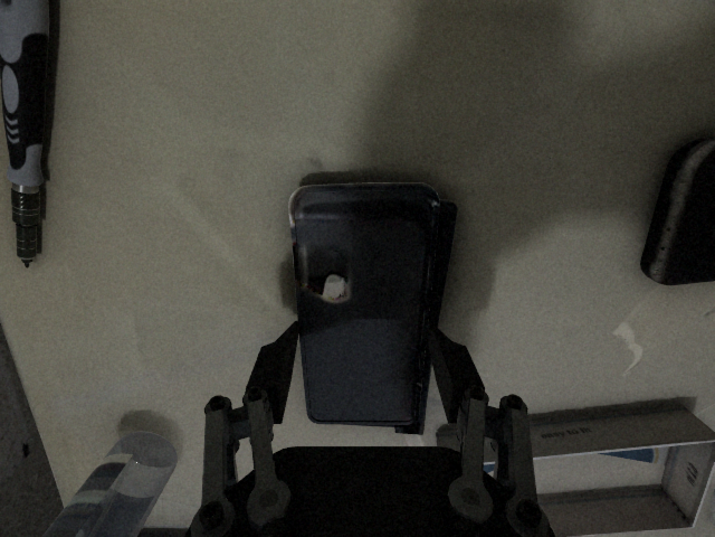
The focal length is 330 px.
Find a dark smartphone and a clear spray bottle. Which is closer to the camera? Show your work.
Dark smartphone: pixel (371, 336), depth ≈ 18.5 cm
Clear spray bottle: pixel (129, 467), depth ≈ 21.4 cm
Depths: 18.5 < 21.4
Closer to the camera: dark smartphone
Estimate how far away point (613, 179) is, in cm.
16.4
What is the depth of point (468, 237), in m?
0.18
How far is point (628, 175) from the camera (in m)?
0.16
